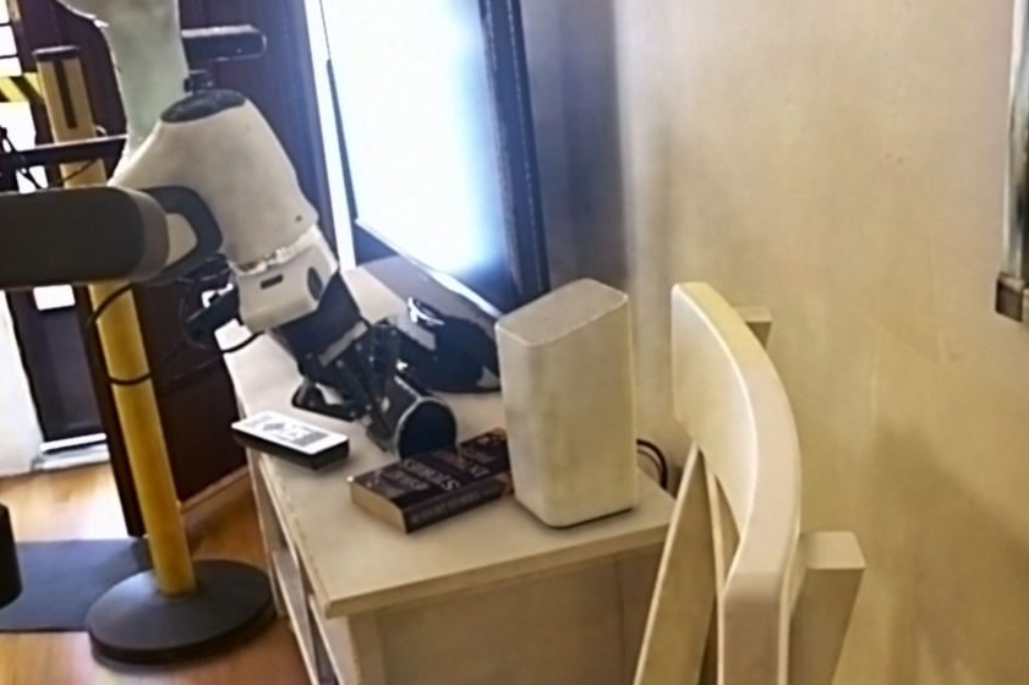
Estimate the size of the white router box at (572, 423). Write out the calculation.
Real size ≈ 22.7 cm
Opposite edges: (559, 288), (583, 524)
Apparent size = sqrt((583 - 559)^2 + (524 - 288)^2) = 237 px
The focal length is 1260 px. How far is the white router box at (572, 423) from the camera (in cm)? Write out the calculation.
Distance from the camera = focal length * real size / apparent size = 1260 * 22.7 / 237 = 120.7 cm
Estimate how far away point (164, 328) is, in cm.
267.1
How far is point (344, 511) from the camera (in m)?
1.284
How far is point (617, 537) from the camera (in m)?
1.177
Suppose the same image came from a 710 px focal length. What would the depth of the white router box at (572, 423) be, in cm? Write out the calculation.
Distance from the camera = focal length * real size / apparent size = 710 * 22.7 / 237 = 68.0 cm
